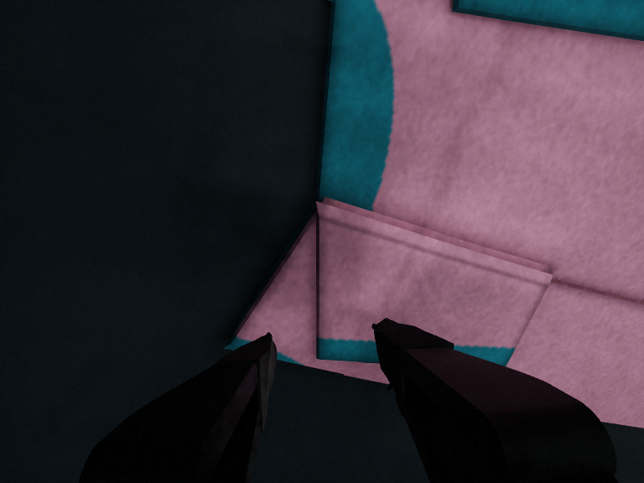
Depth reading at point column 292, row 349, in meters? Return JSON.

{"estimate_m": 0.197}

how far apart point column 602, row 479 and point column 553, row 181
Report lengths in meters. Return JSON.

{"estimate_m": 0.136}

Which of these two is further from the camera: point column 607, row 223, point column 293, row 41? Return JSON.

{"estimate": "point column 607, row 223"}

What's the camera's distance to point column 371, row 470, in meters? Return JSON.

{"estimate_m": 0.256}

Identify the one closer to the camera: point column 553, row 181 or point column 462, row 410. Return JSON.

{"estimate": "point column 462, row 410"}

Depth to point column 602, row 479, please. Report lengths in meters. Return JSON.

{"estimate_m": 0.068}

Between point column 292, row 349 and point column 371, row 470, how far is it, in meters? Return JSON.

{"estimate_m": 0.121}

